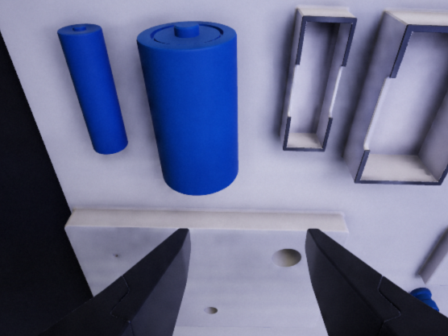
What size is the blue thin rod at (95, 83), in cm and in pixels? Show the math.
True size ~ 5.1 cm
Edges: (77, 24), (117, 152)
Size in pixels = sqrt((117 - 77)**2 + (152 - 24)**2) = 134 px
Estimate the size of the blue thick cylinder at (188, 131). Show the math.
True size ~ 6.2 cm
Edges: (185, 21), (191, 195)
Size in pixels = sqrt((191 - 185)**2 + (195 - 21)**2) = 174 px
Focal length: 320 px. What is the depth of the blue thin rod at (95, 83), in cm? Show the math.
Distance = focal length * true size / size in pixels = 320 * 5.1 / 134 = 12.2 cm
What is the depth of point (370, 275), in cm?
8.7
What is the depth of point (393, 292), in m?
0.079
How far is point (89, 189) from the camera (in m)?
0.170
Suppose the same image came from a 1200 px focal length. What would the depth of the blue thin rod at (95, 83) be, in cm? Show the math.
Distance = focal length * true size / size in pixels = 1200 * 5.1 / 134 = 45.7 cm
